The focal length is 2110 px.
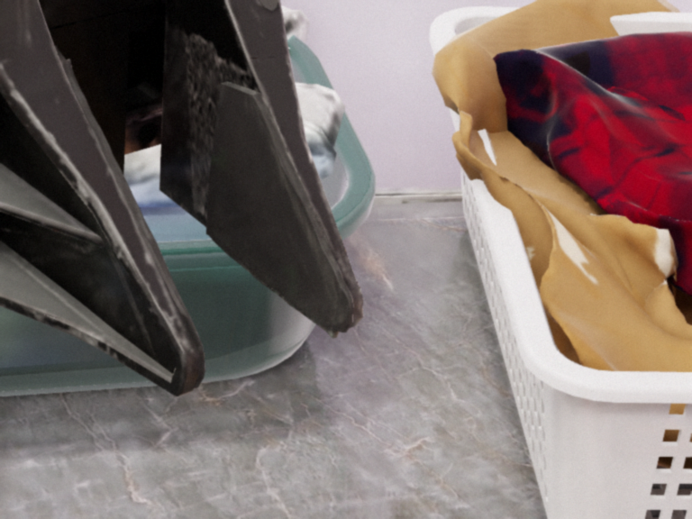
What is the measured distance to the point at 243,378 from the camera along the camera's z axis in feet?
3.132

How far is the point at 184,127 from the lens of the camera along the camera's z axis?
507 millimetres

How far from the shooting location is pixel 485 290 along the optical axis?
101.7 cm

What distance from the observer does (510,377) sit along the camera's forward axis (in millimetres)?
946

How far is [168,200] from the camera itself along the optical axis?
934 mm

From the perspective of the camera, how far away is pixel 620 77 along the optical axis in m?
0.976

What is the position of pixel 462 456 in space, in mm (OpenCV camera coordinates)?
(51, 85, 914)

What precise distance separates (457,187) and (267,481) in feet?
1.063

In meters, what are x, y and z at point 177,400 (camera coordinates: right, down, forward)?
(-0.075, 0.063, 0.936)

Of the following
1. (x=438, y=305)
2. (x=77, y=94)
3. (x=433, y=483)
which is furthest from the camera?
(x=438, y=305)

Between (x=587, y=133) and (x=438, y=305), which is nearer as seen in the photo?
(x=587, y=133)

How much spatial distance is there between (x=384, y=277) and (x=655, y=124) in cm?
17.1

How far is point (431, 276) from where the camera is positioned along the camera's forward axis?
104.6 cm

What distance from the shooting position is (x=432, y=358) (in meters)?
0.981

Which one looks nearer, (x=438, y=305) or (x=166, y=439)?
(x=166, y=439)

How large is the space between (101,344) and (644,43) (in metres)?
0.578

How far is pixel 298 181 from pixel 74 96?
55 millimetres
